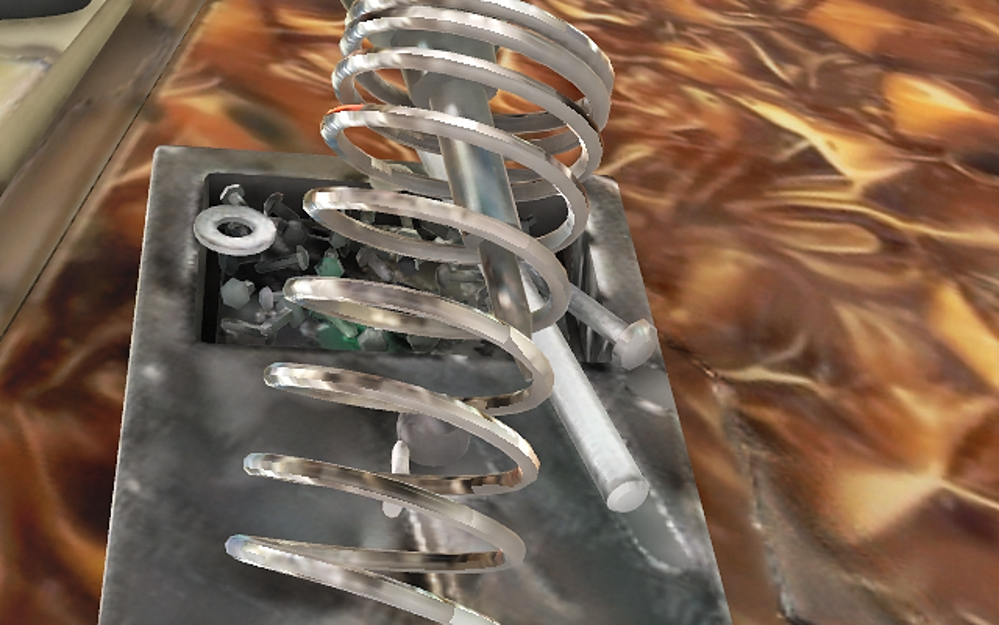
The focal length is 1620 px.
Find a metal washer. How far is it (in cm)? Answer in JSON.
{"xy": [225, 242], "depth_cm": 24.6}
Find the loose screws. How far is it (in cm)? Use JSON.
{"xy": [297, 230], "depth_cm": 25.9}
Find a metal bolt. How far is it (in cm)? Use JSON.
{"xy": [643, 335], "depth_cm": 24.4}
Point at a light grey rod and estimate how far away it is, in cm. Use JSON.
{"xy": [587, 417], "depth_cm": 22.9}
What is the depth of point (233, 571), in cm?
20.6
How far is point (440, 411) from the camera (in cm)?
16.7
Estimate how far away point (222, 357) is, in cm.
23.6
